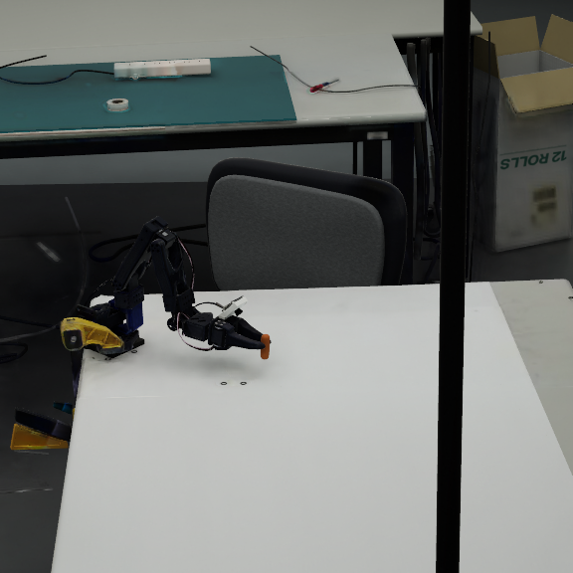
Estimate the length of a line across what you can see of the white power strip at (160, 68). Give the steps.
Real size ≈ 25.8 cm
Edges: (114, 71), (210, 66)
Size in pixels = √((210 − 114)² + (71 − 66)²) = 96 px
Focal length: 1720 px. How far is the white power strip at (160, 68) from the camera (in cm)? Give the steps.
Distance = focal length × real size ÷ size in pixels = 1720 × 25.8 ÷ 96 = 462.2 cm
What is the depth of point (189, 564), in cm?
237.2
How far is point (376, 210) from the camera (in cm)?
380.8
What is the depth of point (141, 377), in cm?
292.6
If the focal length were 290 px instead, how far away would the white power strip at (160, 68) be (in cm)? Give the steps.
Distance = focal length × real size ÷ size in pixels = 290 × 25.8 ÷ 96 = 77.9 cm
